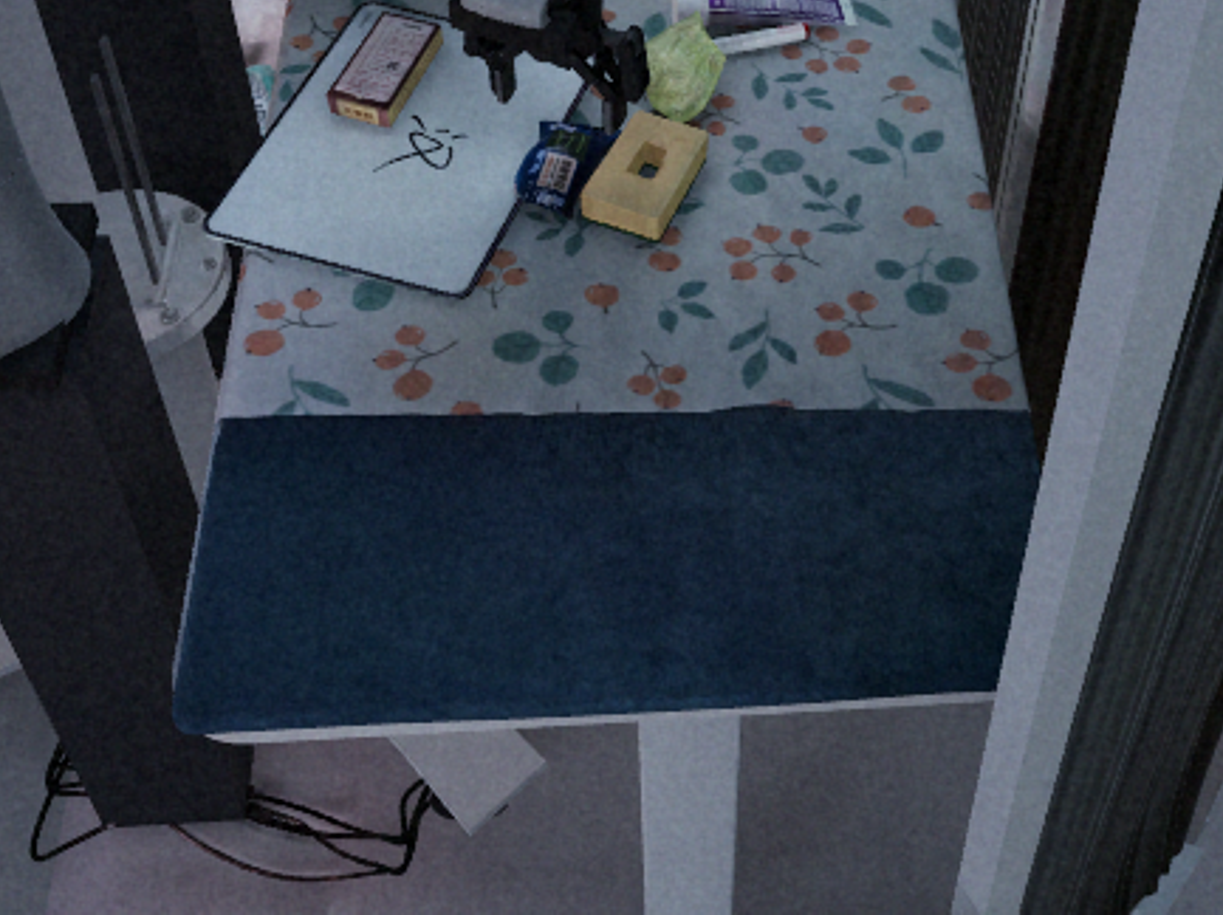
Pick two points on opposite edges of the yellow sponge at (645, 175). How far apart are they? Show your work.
Physical span ≈ 7.3 cm
Edges: (607, 154), (684, 197)
Span in the image = √((684 − 607)² + (197 − 154)²) = 88 px
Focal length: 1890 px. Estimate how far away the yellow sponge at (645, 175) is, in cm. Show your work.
Distance = focal length × physical span / span in the image = 1890 × 7.3 / 88 = 156.8 cm
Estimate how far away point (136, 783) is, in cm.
188.1
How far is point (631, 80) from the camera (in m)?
1.453
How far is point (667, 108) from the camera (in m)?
1.636
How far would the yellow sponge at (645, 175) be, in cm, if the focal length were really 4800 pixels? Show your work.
Distance = focal length × physical span / span in the image = 4800 × 7.3 / 88 = 398.2 cm
